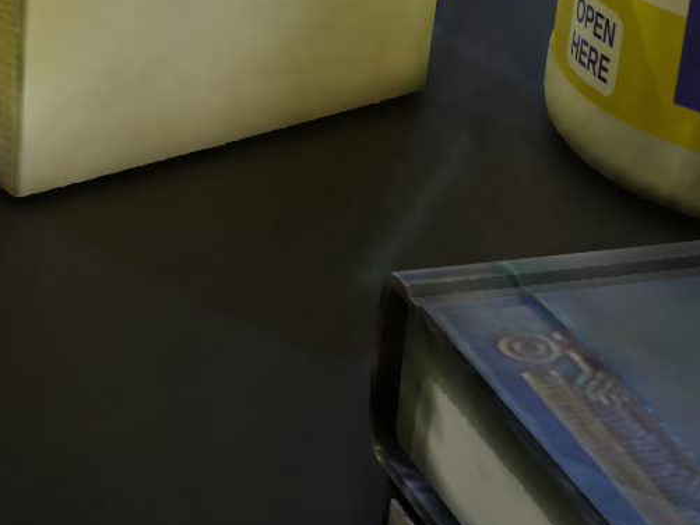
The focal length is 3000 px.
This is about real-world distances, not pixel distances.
The estimated distance from point (600, 353) to point (249, 411) is 95mm.
The estimated distance from point (411, 159) to point (621, 116) is 48mm.
The estimated distance from point (447, 133) to point (581, 436) is 218mm.
In this photo, of point (411, 159) and point (600, 353), the one closer to the camera is point (600, 353).
The distance from the camera to point (447, 133) is 677mm.
